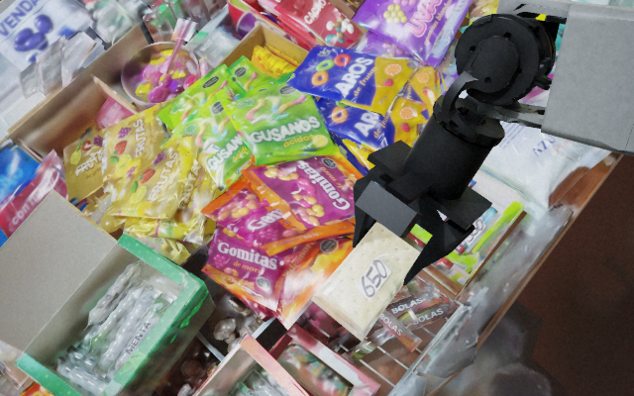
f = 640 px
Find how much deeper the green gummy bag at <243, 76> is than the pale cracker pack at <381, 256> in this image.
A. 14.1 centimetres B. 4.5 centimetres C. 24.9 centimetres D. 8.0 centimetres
C.
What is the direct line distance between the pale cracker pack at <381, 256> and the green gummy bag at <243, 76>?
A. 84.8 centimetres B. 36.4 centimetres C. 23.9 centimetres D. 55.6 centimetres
B.
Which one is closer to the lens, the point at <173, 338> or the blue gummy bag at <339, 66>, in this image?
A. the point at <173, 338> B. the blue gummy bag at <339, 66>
A.
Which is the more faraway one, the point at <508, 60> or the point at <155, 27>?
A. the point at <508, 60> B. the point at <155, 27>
B.
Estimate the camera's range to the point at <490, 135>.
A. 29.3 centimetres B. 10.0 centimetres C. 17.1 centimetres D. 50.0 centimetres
D.
